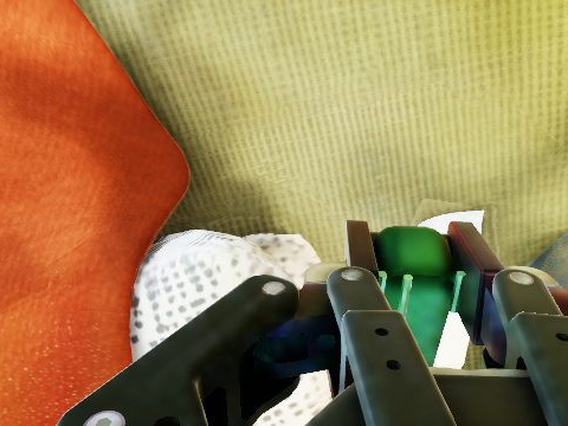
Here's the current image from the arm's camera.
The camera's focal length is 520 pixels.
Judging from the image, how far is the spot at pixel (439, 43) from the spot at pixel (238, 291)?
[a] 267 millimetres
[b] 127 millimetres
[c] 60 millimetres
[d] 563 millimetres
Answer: [a]
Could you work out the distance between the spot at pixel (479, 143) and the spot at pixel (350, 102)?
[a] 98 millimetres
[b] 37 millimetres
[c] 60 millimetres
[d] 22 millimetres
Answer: [a]
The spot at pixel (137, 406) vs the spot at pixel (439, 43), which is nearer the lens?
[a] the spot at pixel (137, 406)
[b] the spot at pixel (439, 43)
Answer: [a]
